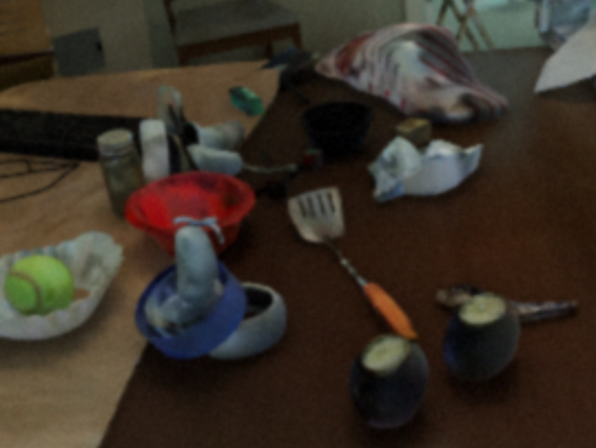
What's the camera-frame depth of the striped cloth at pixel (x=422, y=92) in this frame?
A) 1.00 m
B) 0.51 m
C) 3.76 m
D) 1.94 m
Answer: A)
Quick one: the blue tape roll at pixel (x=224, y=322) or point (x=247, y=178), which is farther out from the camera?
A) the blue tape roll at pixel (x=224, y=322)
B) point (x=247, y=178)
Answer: B)
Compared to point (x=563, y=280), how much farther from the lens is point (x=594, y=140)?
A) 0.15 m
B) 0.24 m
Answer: B)
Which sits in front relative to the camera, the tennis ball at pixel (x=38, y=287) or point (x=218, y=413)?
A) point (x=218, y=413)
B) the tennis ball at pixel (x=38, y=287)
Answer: A)
